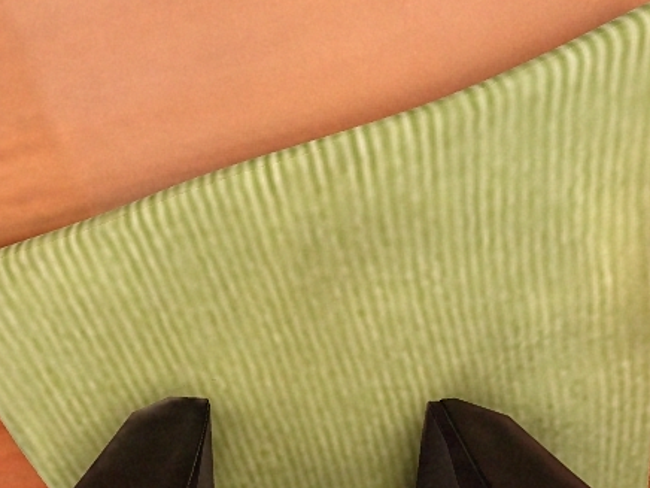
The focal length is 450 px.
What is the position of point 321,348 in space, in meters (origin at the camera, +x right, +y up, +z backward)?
(-0.001, -0.016, -0.068)

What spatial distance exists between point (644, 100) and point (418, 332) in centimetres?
4.1

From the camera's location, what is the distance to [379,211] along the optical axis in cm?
6.2

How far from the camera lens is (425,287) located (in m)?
0.066

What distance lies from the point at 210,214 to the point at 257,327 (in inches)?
0.72

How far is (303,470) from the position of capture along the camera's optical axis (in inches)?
2.95

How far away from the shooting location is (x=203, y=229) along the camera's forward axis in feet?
0.199

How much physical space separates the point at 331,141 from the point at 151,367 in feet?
0.141

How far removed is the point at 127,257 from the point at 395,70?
4.5 cm

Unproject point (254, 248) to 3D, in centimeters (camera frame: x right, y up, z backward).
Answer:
(-1.0, -0.1, -6.2)

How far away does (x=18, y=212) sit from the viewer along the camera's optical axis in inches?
2.50

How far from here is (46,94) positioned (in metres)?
0.059

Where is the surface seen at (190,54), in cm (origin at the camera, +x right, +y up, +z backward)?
(-1.8, 2.5, -5.9)

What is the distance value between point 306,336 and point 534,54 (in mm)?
50

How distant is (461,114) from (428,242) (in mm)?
17

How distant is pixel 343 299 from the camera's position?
0.066 metres

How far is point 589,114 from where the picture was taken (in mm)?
61

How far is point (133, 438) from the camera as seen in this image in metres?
0.059
